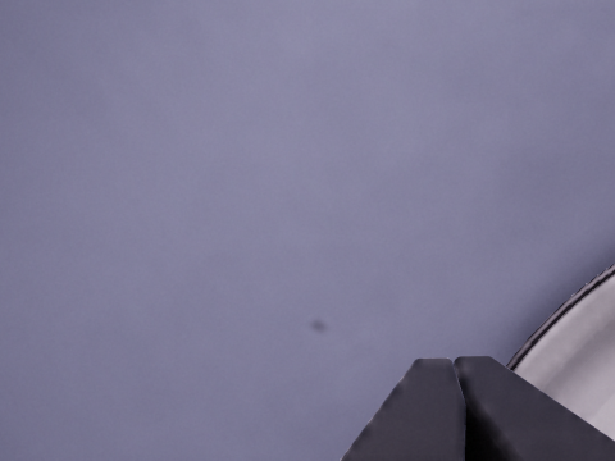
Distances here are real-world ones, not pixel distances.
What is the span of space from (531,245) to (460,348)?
0.029 m

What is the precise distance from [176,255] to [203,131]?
3.3cm

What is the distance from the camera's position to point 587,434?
0.083m

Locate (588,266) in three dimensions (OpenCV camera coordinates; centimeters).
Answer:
(6.4, 0.8, 22.2)

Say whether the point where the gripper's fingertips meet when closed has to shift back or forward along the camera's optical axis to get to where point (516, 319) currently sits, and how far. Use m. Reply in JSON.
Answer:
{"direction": "forward", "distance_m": 0.113}

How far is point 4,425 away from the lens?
0.249m

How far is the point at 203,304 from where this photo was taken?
24.4 cm

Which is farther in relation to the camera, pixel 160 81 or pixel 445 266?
pixel 160 81

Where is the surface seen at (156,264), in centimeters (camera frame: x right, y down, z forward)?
(-3.8, 0.9, 25.0)

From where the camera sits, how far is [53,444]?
0.803ft

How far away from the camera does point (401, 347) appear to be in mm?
228

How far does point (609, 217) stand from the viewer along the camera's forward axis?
224mm

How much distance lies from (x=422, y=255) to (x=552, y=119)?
4.5 centimetres

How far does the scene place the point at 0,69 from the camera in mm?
276

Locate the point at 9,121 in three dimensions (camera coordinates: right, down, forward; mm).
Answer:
(-81, -30, 271)

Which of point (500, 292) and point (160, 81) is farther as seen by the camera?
point (160, 81)

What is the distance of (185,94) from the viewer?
0.852ft

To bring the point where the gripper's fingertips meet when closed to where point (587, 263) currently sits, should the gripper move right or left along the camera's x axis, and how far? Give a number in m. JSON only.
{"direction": "right", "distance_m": 0.048}

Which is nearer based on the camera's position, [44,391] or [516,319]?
[516,319]

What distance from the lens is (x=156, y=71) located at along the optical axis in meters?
0.264

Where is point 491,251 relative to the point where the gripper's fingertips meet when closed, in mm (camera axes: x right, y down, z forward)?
(27, -14, 118)

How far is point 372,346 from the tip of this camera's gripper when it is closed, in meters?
0.120

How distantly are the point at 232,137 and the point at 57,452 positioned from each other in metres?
0.090

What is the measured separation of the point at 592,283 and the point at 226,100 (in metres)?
0.111
